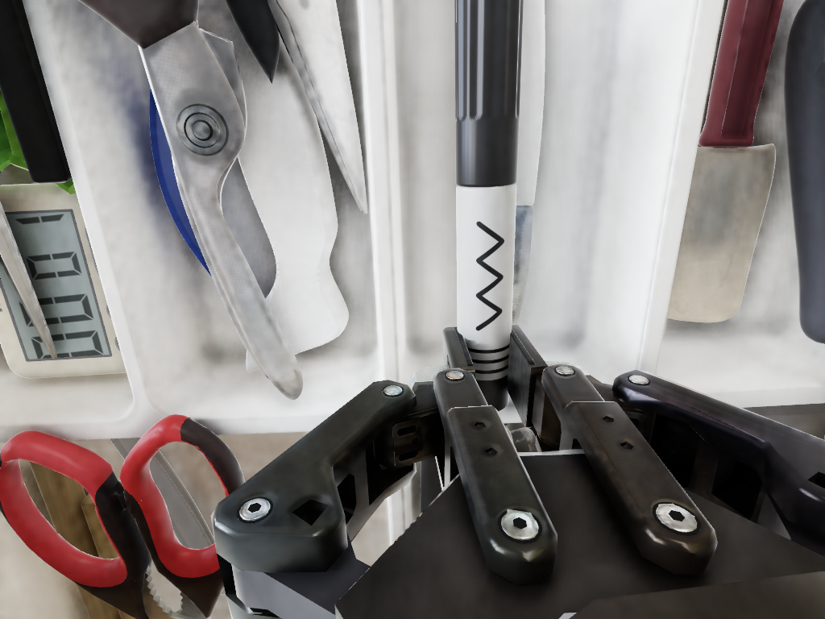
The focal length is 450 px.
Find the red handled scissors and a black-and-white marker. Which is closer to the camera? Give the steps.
Red handled scissors: pixel (127, 500), depth ≈ 17.2 cm
Black-and-white marker: pixel (484, 233), depth ≈ 14.3 cm
Depths: 14.3 < 17.2
Closer: black-and-white marker
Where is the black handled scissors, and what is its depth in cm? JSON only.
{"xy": [195, 97], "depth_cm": 13.2}
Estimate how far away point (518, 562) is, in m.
0.067
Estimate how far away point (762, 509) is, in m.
0.096
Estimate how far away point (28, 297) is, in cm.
16.9
